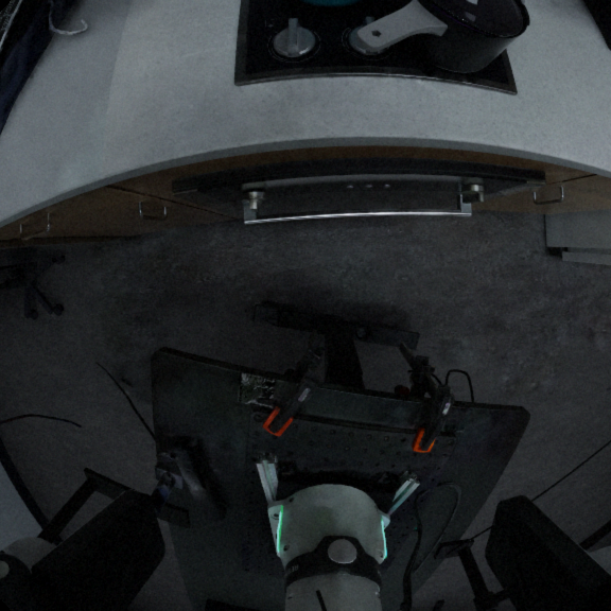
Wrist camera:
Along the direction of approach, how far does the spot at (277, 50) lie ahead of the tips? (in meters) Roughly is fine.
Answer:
0.14 meters.
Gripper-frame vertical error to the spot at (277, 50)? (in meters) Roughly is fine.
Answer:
Up: 0.31 meters.
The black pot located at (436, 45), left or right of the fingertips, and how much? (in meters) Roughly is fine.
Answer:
Right: 0.09 meters.
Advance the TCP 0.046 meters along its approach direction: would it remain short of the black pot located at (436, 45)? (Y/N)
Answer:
Y.
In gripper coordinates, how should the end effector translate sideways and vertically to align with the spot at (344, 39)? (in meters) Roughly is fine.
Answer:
Right: 0.01 meters / up: 0.33 meters.
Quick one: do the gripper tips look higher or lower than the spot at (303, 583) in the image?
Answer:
Higher.
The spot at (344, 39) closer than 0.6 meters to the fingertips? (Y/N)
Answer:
Y.
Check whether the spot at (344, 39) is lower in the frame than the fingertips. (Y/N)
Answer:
N.
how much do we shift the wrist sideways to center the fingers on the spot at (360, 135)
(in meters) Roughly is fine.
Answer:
Right: 0.03 meters.
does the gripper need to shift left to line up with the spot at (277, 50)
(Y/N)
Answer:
Y.
